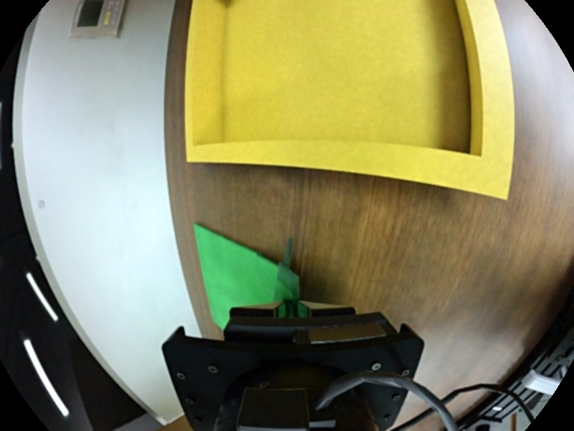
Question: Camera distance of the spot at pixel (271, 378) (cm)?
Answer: 5.7 centimeters

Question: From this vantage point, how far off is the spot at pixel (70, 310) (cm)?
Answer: 34.3 centimeters

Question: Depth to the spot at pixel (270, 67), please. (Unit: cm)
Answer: 22.5 centimeters

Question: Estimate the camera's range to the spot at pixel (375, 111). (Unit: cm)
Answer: 17.2 centimeters

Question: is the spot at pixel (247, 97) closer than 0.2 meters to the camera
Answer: no

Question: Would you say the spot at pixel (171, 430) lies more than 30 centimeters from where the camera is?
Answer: yes

